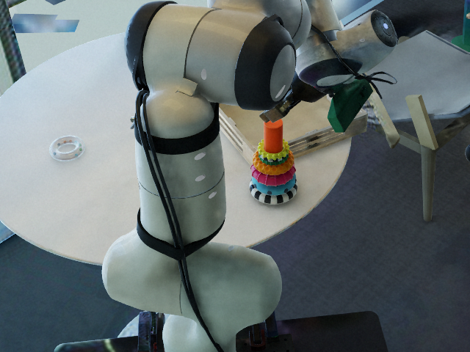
- Judging by the image, how wide do you think the clear ring at pixel (74, 153) is?
- Around 0.08m
- Distance between the lime green bumpy ring at pixel (270, 155) and the orange ring at pixel (261, 169) please
- Around 0.04m
